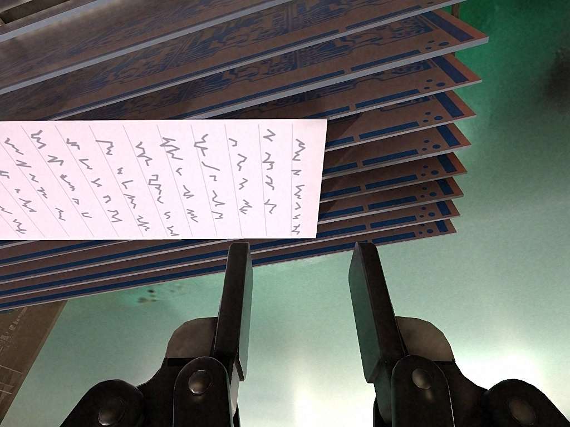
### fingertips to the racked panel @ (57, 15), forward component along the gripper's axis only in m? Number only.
0.042

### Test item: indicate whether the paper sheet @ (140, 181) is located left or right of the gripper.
left

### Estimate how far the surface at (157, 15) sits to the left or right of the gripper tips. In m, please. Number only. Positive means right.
-0.066

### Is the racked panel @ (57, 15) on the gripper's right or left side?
left

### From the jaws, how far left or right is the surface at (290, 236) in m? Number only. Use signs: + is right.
-0.003

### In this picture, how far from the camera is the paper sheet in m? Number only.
0.142

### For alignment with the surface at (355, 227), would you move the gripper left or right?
right

